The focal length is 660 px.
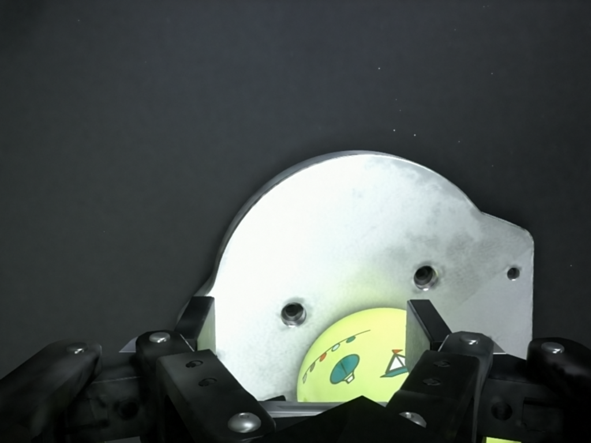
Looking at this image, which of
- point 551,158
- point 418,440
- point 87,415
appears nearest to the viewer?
point 418,440

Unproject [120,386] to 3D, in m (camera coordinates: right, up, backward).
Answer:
(-0.040, -0.037, -0.148)

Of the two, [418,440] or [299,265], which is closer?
[418,440]

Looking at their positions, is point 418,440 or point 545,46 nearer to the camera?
point 418,440

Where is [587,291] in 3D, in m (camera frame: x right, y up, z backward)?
(0.165, -0.040, -0.371)

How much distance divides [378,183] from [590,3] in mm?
147

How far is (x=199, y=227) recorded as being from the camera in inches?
13.19

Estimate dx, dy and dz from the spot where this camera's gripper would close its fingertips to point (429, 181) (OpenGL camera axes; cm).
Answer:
(6.2, 5.1, -11.9)

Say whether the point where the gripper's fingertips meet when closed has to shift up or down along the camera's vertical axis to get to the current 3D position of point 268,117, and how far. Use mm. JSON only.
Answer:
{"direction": "up", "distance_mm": 84}

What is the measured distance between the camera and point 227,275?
0.321 m

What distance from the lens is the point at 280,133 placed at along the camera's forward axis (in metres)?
0.331

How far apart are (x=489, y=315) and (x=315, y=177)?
0.119 meters

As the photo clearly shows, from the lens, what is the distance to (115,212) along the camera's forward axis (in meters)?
0.328

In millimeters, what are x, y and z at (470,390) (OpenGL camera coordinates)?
(32, -32, -122)

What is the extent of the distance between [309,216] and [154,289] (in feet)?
0.294

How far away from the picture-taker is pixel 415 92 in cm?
33.6

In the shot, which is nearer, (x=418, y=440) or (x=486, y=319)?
(x=418, y=440)

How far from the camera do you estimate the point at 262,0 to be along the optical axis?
31.7 cm

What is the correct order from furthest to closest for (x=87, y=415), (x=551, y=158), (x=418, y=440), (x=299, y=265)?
1. (x=551, y=158)
2. (x=299, y=265)
3. (x=87, y=415)
4. (x=418, y=440)

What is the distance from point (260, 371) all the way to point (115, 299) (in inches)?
3.27

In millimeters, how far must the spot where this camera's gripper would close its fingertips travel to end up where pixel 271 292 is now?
121

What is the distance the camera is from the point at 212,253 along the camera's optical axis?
1.111 feet

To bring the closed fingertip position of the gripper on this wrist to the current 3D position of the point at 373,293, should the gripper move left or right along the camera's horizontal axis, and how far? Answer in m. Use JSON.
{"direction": "right", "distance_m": 0.035}

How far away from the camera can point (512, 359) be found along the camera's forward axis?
0.524 feet

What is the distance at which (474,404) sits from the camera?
0.130 m

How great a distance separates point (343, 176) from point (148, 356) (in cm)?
18.9

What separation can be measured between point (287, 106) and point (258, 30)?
39mm
